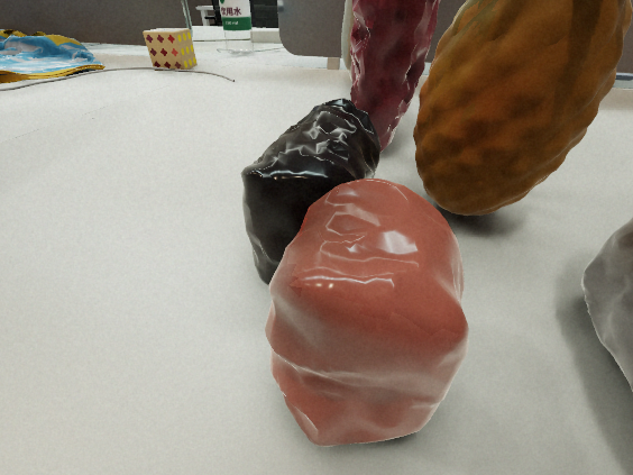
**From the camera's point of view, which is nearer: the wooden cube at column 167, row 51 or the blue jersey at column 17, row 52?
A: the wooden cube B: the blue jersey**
A

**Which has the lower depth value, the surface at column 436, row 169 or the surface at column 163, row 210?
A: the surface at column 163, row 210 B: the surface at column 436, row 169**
B

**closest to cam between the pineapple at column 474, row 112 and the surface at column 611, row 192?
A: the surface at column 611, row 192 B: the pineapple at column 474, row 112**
B

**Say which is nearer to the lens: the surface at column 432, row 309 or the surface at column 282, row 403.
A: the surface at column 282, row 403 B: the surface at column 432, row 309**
B

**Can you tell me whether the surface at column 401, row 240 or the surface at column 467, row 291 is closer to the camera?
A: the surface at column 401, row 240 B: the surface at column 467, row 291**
A

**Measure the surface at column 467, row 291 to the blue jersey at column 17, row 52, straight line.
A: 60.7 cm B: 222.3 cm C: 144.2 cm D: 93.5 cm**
D

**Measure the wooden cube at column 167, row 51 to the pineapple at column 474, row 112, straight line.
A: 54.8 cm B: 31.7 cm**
A

